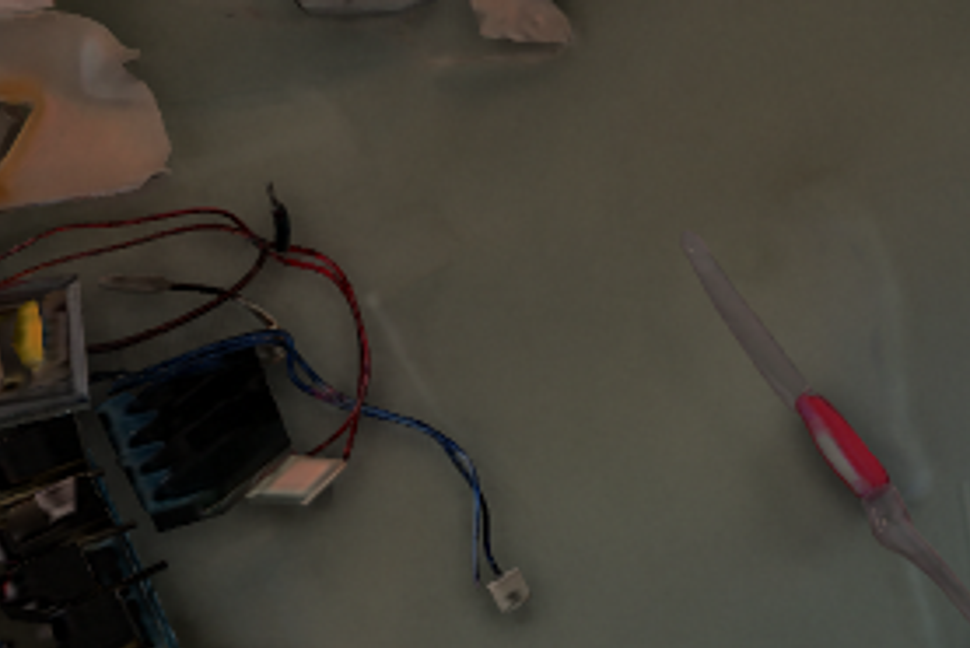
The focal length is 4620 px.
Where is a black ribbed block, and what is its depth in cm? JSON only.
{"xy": [204, 436], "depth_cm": 139.3}
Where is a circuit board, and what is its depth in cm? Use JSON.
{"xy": [50, 555], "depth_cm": 136.6}
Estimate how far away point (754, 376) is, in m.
1.39
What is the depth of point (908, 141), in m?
1.41
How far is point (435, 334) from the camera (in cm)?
140.7
